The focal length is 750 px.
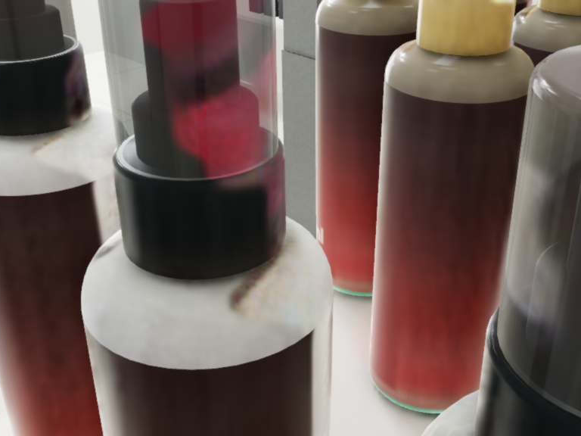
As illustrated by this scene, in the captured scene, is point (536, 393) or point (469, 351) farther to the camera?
point (469, 351)

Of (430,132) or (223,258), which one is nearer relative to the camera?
(223,258)

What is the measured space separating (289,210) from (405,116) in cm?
101.9

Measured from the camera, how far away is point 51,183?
7.09 inches

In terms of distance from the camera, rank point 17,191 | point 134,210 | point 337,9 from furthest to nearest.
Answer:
point 337,9 → point 17,191 → point 134,210

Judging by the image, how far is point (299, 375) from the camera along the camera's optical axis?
13.2 cm

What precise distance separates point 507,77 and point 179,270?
13.6cm

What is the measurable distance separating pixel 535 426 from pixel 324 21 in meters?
0.246

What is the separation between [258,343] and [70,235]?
83mm

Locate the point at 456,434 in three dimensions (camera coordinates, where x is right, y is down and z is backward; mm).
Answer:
(21, 28, -95)

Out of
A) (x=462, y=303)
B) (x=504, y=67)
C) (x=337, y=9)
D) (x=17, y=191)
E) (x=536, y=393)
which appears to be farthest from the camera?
(x=337, y=9)

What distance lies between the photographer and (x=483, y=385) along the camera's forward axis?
0.083m

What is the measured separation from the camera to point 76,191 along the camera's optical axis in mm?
184

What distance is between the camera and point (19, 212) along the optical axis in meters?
0.181

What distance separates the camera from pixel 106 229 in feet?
0.635

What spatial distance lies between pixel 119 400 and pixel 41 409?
0.091 m

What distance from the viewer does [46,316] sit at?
0.196 m

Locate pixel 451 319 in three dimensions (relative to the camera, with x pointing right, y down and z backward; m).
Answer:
(0.055, 0.035, -0.256)

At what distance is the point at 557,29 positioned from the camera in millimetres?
264

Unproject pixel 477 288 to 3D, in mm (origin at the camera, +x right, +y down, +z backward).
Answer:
(64, 24, -252)

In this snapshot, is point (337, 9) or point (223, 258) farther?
point (337, 9)

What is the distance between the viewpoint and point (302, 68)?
1109 millimetres

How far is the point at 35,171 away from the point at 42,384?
0.208ft
